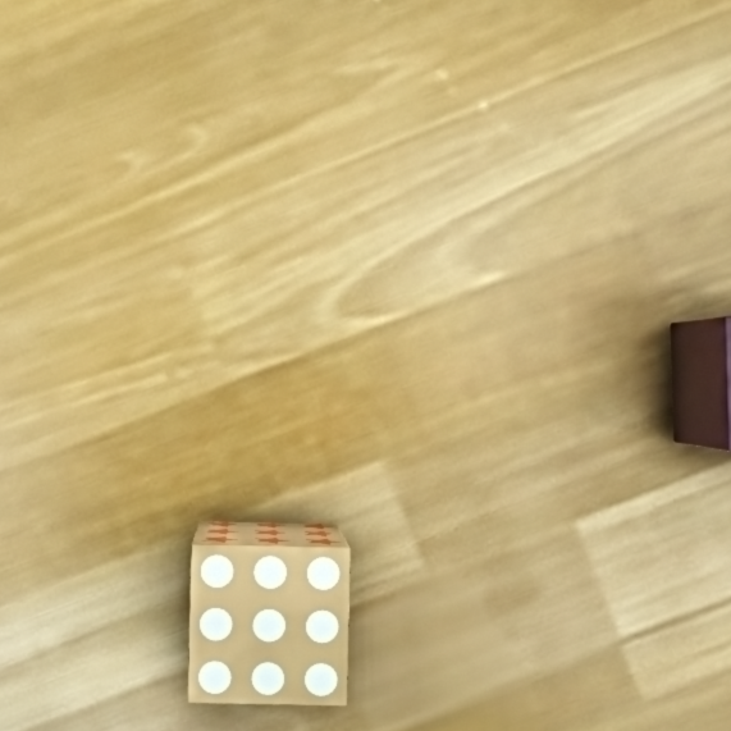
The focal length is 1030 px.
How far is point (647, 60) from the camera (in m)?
0.219
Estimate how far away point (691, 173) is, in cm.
21.9
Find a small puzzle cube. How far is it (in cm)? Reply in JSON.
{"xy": [273, 622], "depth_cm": 18.9}
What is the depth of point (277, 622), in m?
0.189
